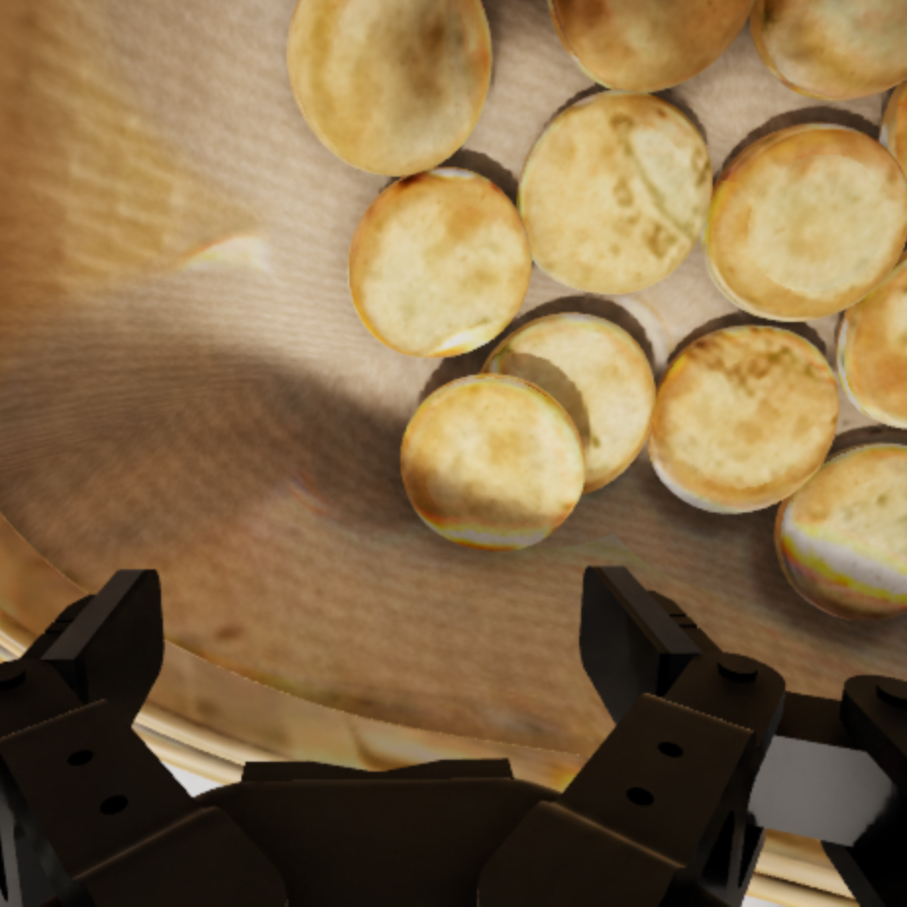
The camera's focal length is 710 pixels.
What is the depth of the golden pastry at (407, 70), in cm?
32.3
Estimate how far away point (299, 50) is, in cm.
29.3
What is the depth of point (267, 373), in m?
0.364
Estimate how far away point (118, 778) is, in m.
0.070
